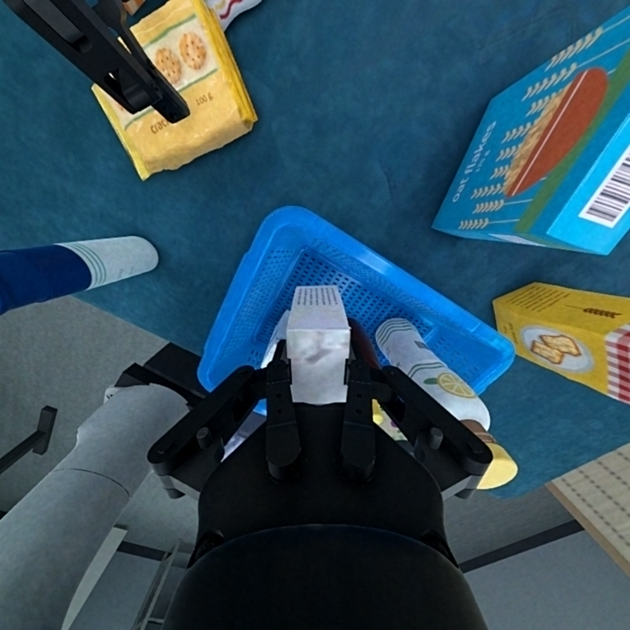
<question>What's the z-distance of the point at (495, 124) from the camera (centimetres)?</question>
<answer>22.0</answer>
<question>How far back from the lens is the point at (6, 550) (centimetres)?</question>
<answer>20.6</answer>
<question>How far back from the lens is the point at (53, 266) (centimetres)?</question>
<answer>18.6</answer>
